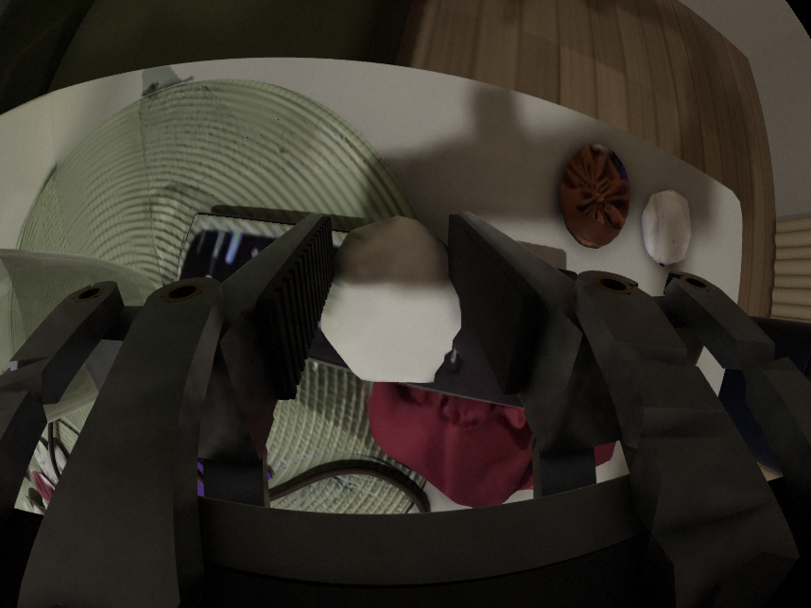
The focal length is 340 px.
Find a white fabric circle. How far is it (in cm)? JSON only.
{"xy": [387, 277], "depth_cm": 11.0}
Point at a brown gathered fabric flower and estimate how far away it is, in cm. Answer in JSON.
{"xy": [584, 209], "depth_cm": 17.4}
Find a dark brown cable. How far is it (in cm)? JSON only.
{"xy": [395, 479], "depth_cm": 18.0}
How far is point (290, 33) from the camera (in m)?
0.42
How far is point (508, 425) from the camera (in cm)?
17.3
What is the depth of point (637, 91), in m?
0.90
